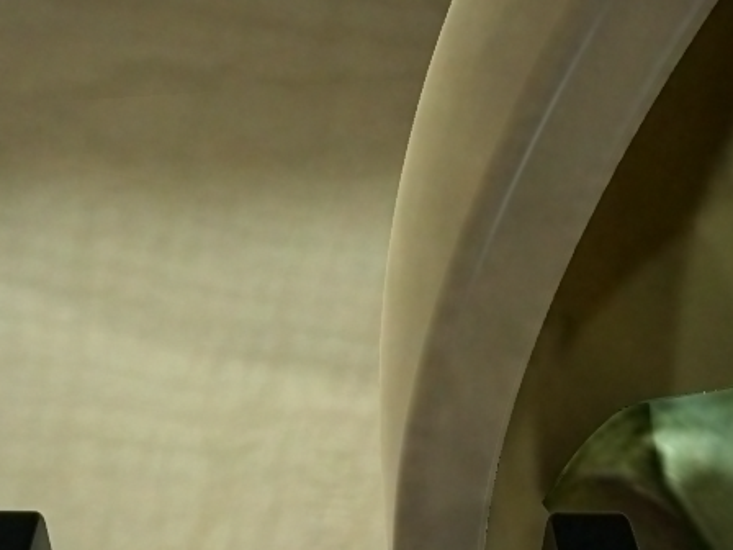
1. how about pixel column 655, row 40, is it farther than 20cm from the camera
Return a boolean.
False
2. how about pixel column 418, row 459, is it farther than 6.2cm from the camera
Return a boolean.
True
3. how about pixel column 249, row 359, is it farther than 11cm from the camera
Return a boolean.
True
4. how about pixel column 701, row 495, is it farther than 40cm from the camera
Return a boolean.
False
